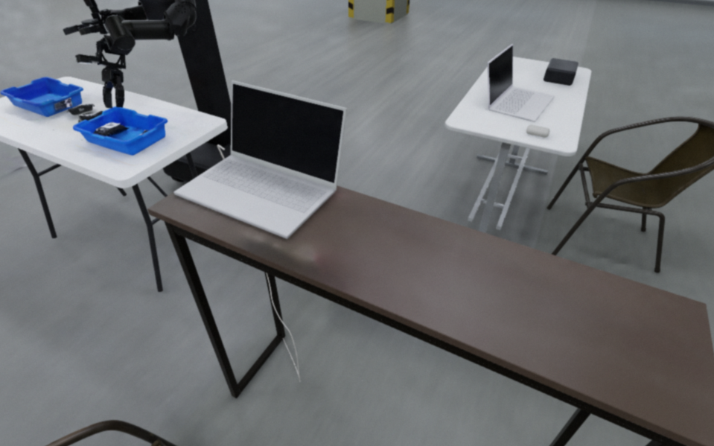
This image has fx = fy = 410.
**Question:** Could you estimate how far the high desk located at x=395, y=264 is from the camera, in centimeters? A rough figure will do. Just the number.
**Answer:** 92

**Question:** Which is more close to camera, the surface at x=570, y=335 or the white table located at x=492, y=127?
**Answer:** surface at x=570, y=335

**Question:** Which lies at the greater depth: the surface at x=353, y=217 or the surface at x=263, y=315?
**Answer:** surface at x=263, y=315

